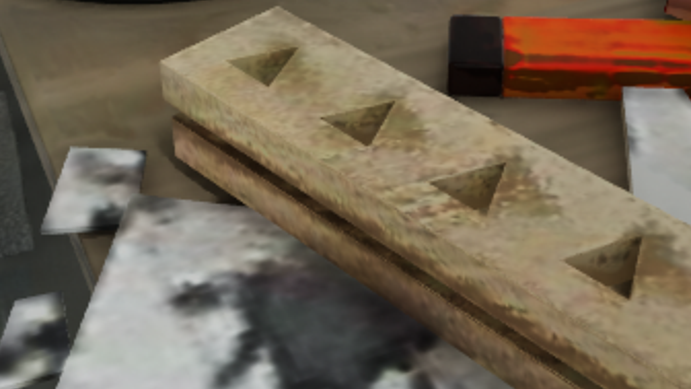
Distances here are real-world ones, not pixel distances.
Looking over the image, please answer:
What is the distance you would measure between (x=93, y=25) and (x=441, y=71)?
153 millimetres

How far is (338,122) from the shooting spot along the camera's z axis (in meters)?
0.375

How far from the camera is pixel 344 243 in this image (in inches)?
14.30

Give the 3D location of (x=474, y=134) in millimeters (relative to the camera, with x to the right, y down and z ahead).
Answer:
(40, -18, 362)

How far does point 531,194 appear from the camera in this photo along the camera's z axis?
1.103ft

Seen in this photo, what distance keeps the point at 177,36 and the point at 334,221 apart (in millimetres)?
178

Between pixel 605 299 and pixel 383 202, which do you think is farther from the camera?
pixel 383 202

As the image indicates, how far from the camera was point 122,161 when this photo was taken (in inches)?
16.75

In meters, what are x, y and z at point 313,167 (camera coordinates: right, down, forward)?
(-0.009, -0.008, 0.356)

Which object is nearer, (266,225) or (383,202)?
(383,202)

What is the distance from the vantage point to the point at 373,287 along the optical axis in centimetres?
36.1

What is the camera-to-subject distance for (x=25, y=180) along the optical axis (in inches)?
35.35

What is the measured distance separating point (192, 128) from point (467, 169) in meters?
0.108

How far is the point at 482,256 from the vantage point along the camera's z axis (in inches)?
12.36

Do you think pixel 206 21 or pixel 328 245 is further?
pixel 206 21

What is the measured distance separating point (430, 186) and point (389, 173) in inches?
0.52

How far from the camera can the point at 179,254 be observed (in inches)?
14.94

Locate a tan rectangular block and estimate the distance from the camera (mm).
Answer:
(576, 336), 295 mm
